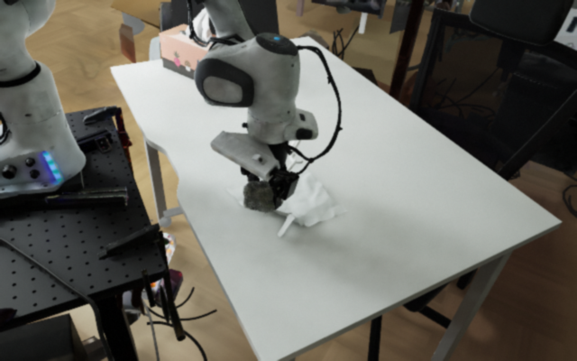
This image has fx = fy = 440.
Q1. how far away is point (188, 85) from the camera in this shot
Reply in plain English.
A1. Roughly 145.5 centimeters.

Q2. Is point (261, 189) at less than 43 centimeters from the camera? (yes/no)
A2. no

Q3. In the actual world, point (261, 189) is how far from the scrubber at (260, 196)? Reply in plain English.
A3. Looks like 1.5 centimeters.

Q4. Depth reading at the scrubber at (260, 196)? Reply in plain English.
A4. 88.8 centimeters, roughly.

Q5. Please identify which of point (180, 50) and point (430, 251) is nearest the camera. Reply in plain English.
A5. The nearer one is point (430, 251).

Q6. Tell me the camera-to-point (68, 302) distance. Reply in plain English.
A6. About 76.7 centimeters.

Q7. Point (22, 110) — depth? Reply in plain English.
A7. The depth is 82.8 centimeters.

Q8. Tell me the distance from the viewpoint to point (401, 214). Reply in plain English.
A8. It's roughly 104.4 centimeters from the lens.

